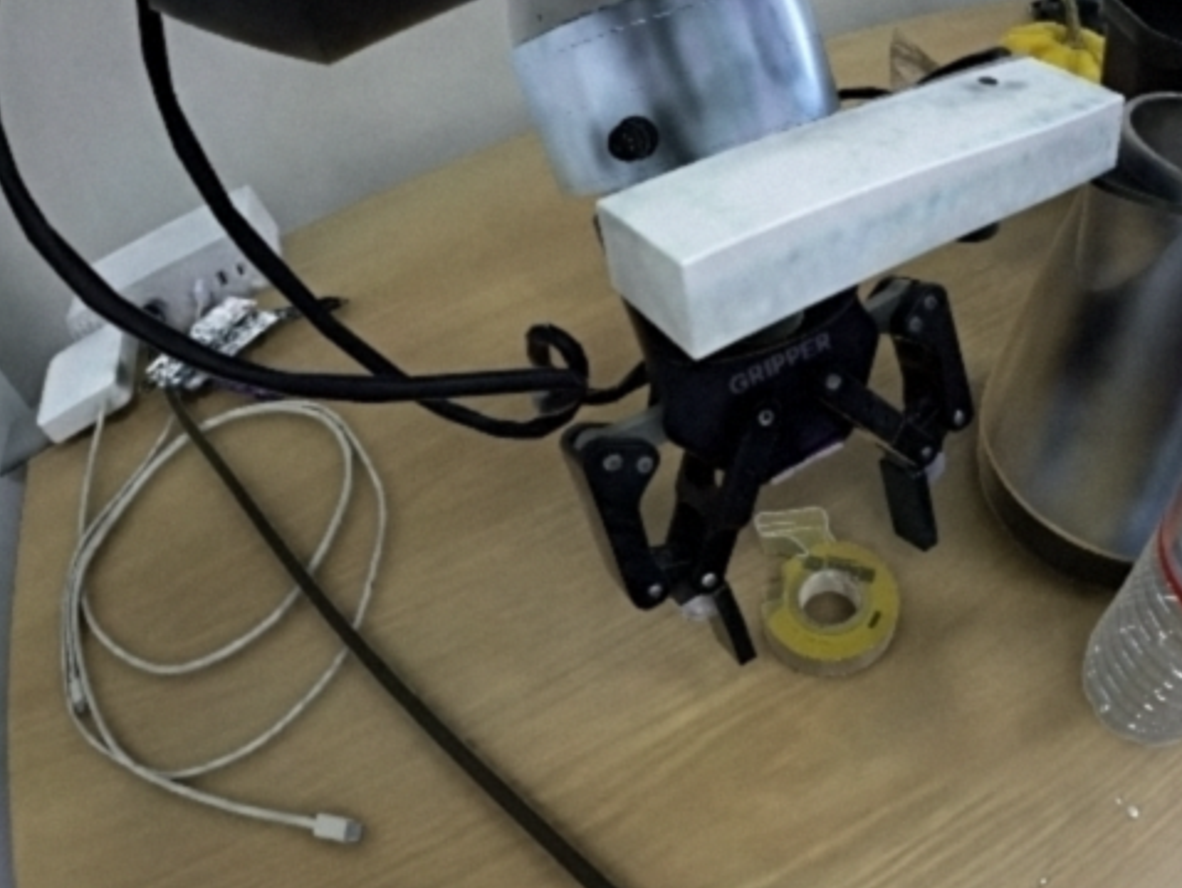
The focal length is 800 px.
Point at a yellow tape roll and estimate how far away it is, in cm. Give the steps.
Location: (866, 572)
Edge pixels: (764, 595), (897, 585)
Size in the image = sqrt((897 - 764)^2 + (595 - 585)^2) = 133 px
Actual size: about 5.5 cm
Depth = focal length * actual size / size in the image = 800 * 5.5 / 133 = 33.1 cm
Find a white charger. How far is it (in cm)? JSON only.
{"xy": [107, 357], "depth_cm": 46.4}
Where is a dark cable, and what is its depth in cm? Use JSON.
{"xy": [406, 698], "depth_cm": 30.5}
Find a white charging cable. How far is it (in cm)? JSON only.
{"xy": [344, 829], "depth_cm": 27.4}
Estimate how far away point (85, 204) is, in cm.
55.4
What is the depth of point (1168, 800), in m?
0.251
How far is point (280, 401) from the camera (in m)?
0.452
